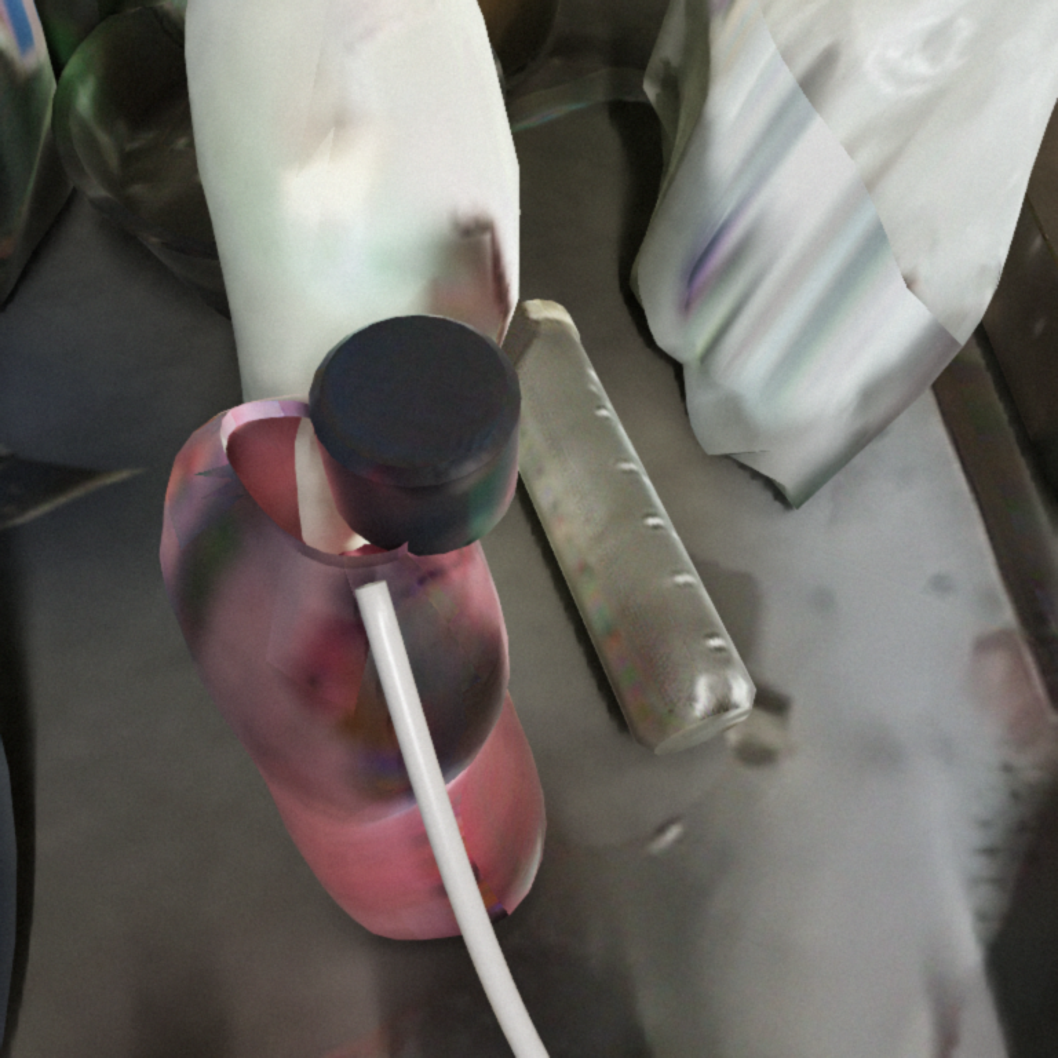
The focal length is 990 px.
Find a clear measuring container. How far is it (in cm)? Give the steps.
Pixel: (646, 571)
Opposite edges: (553, 551), (659, 498)
Size in the image = √((659 − 553)² + (551 − 498)²) = 119 px
True size ≈ 3.8 cm
Distance from the camera = focal length × true size ÷ size in the image = 990 × 3.8 ÷ 119 = 31.6 cm
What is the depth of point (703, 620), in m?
0.296
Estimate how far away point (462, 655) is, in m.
0.163
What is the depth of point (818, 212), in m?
0.319
